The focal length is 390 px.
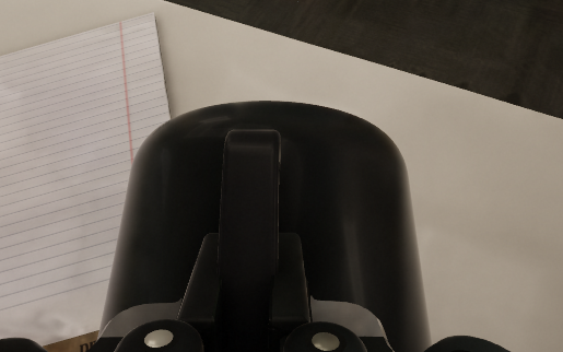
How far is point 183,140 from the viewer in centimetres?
12.6

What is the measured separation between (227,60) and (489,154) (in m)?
0.218

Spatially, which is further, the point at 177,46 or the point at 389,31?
the point at 389,31

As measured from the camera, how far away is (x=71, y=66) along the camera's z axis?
344 millimetres

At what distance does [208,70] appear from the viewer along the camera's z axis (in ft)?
1.093

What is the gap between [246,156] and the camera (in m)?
0.084

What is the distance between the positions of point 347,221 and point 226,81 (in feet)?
0.782

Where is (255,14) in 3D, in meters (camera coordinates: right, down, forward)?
(-0.129, -0.788, 1.859)

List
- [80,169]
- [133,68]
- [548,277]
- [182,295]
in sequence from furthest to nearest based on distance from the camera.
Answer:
[133,68], [80,169], [548,277], [182,295]

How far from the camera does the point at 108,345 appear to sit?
62 millimetres

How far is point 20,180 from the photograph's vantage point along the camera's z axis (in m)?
0.294

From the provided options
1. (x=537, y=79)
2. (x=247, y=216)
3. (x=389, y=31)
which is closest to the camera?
(x=247, y=216)

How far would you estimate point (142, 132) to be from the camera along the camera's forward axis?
30.2cm

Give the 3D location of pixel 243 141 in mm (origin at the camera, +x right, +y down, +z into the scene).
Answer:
(-9, -8, 85)

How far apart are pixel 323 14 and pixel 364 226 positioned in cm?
187.1

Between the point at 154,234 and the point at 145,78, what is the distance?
0.804 ft

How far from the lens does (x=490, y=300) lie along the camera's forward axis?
9.18 inches

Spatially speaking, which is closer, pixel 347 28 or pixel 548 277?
pixel 548 277

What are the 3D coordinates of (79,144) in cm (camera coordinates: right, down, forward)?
(-16.2, -2.5, 30.3)

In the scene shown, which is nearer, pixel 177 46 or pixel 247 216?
pixel 247 216

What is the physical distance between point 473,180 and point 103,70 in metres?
0.313

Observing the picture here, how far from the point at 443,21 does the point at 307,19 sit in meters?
0.602

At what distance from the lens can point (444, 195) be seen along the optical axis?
263 millimetres
